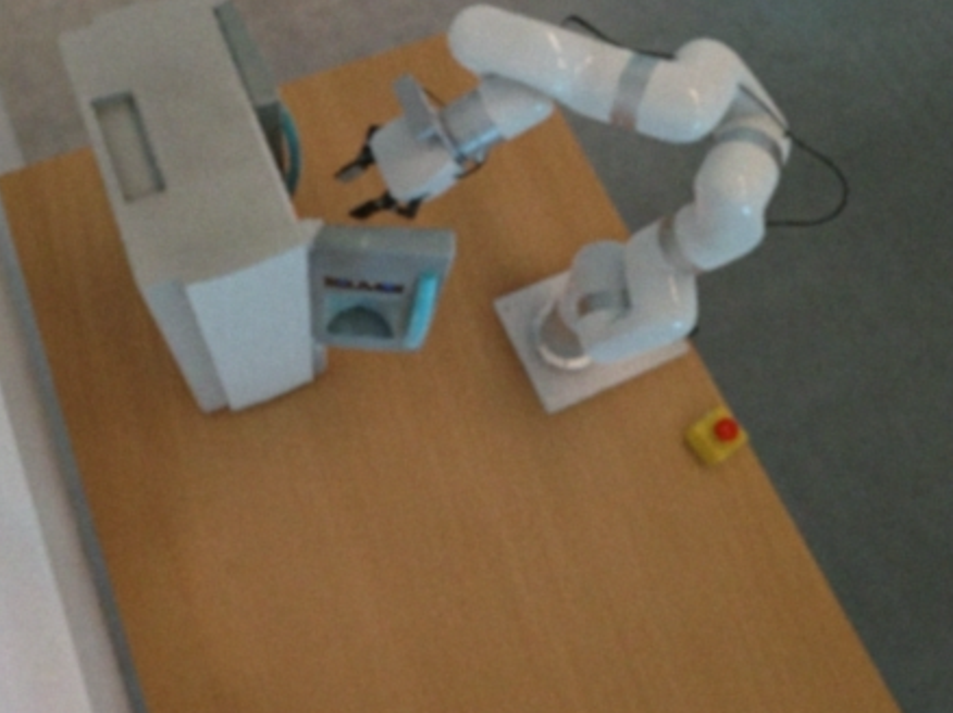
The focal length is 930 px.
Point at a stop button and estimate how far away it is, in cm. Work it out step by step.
Position in the image: (712, 448)
Edges: (701, 419), (730, 454)
Span in pixels = sqrt((730 - 701)**2 + (454 - 419)**2) = 45 px
True span ~ 7.1 cm
Distance = focal length * true span / span in pixels = 930 * 7.1 / 45 = 146.7 cm
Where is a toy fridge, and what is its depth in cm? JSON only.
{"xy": [268, 298], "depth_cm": 114.1}
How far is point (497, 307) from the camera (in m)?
1.652
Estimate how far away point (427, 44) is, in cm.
186.7
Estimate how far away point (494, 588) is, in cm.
146.7
